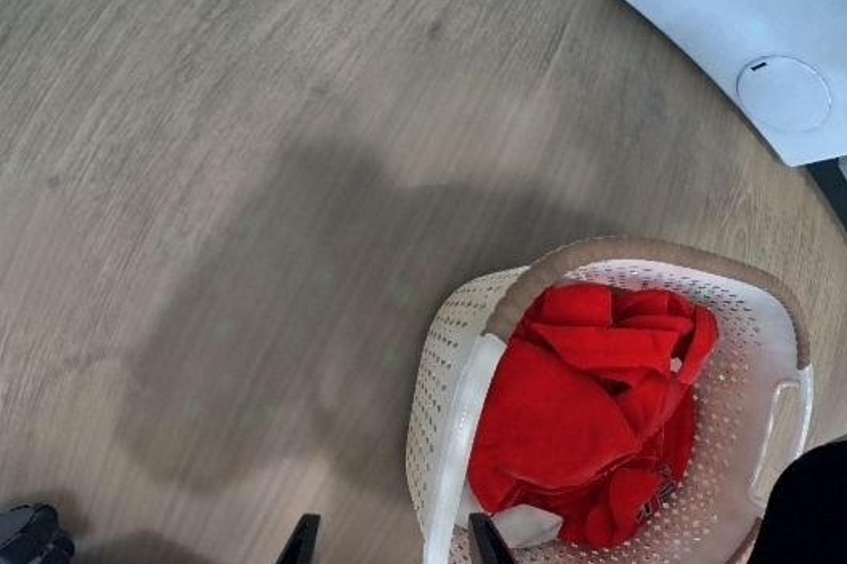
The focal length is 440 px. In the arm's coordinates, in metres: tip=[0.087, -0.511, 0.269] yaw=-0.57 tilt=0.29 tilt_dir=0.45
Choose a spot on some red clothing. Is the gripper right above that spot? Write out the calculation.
Red clothing: at (613, 351)
Spot straight below the gripper: (344, 373)
Offset right in the image ≈ 0.164 m
Offset up in the image ≈ 0.020 m
Image right, in the arm's axes = (cos(yaw), sin(yaw)) = (cos(-0.57), sin(-0.57)) = (0.842, -0.540)
Image up, in the arm's axes = (-sin(yaw), cos(yaw)) = (0.540, 0.842)
Move = offset right · image right + offset up · image up = 0.164 · (0.842, -0.540) + 0.020 · (0.540, 0.842) = (0.149, -0.072) m
New position = tip + move = (0.087, -0.511) + (0.149, -0.072) = (0.236, -0.583) m
Distance to move = √(0.149² + (-0.072)²) = 0.165 m
Lined up (within 0.02 m)? 0.165 ≥ 0.02, so no
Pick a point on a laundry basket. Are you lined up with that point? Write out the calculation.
Laundry basket: at (780, 348)
Spot straight below the gripper: (344, 373)
Offset right in the image ≈ 0.307 m
Offset up in the image ≈ 0.013 m
Image right, in the arm's axes = (cos(yaw), sin(yaw)) = (cos(-0.57), sin(-0.57)) = (0.842, -0.540)
Image up, in the arm's axes = (-sin(yaw), cos(yaw)) = (0.540, 0.842)
Move = offset right · image right + offset up · image up = 0.307 · (0.842, -0.540) + 0.013 · (0.540, 0.842) = (0.266, -0.155) m
New position = tip + move = (0.087, -0.511) + (0.266, -0.155) = (0.353, -0.666) m
Distance to move = √(0.266² + (-0.155)²) = 0.308 m
Lined up (within 0.02 m)? 0.308 ≥ 0.02, so no
